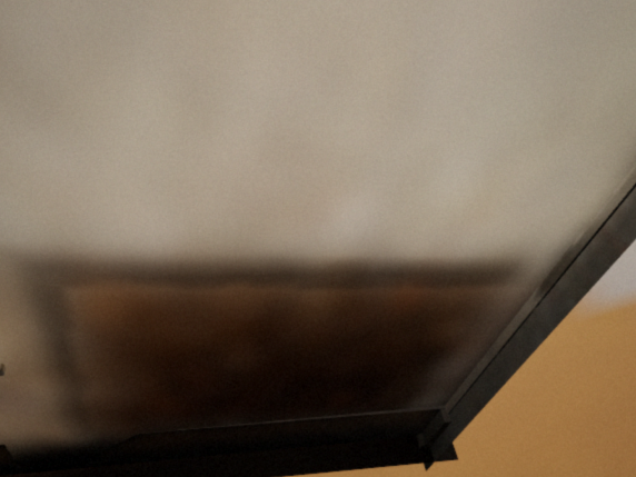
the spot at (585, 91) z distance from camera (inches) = 23.8
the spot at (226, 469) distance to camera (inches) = 47.3
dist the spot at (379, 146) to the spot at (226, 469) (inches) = 38.3
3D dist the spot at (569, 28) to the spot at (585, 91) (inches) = 4.0
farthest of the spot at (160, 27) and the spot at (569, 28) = spot at (569, 28)
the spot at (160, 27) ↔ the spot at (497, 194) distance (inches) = 20.2
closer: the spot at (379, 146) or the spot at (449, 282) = spot at (379, 146)
